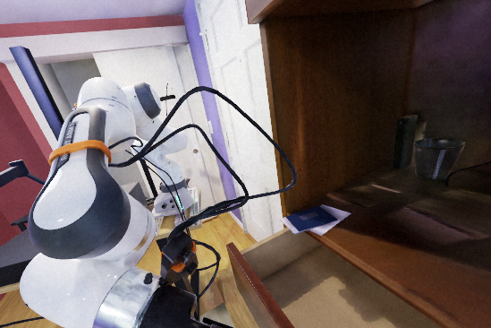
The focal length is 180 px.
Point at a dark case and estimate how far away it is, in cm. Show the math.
Location: (409, 134)
Edges: (401, 168), (407, 115)
Apparent size = √((407 - 401)² + (168 - 115)²) = 53 px
Physical size ≈ 12.9 cm
Distance from the camera = focal length · physical size / apparent size = 180 · 12.9 / 53 = 43.8 cm
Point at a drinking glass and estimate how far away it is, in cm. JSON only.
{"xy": [439, 153], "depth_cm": 37.0}
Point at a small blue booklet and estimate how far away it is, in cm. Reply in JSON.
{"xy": [319, 224], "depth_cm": 33.9}
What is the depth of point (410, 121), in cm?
42.9
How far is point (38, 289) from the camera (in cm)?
23.0
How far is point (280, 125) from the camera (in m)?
0.336
